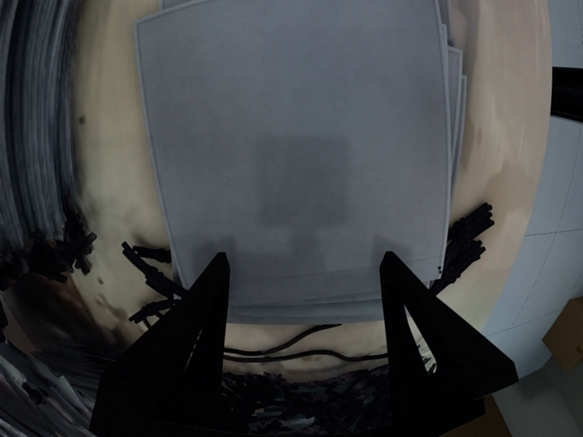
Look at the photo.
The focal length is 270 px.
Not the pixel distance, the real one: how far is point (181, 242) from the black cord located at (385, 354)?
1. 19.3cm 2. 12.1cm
1

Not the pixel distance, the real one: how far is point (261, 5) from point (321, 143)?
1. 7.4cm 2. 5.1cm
1

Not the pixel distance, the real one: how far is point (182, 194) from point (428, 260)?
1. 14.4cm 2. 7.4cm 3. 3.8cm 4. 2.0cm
1

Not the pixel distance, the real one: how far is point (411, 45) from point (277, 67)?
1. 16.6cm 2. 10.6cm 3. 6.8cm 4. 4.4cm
3

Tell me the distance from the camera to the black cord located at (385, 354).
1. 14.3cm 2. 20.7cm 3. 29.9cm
2

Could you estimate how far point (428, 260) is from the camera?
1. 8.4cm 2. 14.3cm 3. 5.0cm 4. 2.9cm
2

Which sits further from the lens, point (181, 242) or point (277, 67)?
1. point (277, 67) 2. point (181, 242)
2

